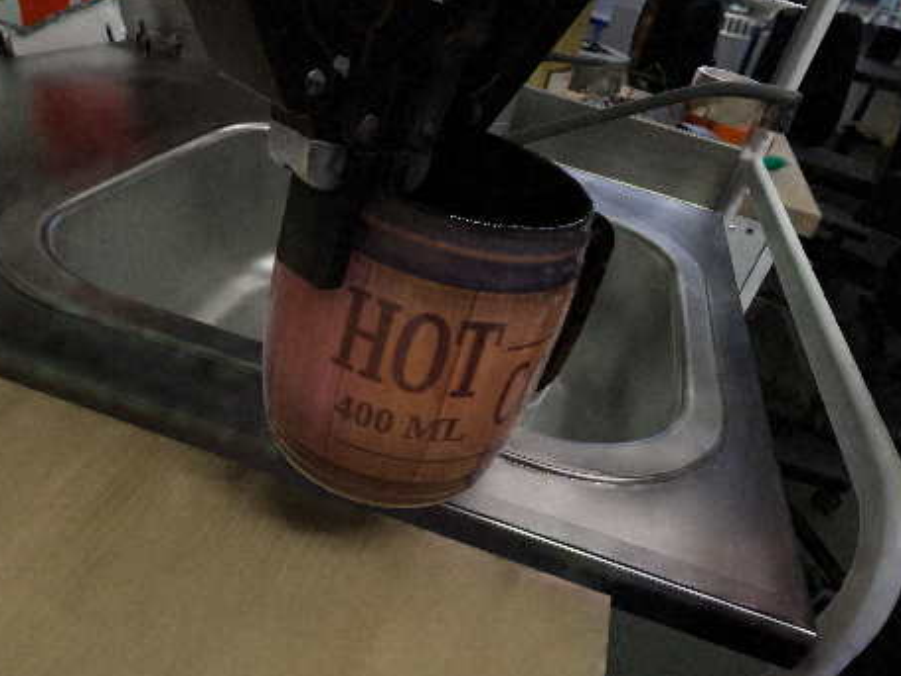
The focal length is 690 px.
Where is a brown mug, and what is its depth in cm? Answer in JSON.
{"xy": [494, 250], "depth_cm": 17.4}
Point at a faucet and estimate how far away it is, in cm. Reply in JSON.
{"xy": [781, 115], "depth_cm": 52.8}
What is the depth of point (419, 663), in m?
0.24
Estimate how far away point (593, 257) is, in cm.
25.2
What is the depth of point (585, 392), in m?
0.65
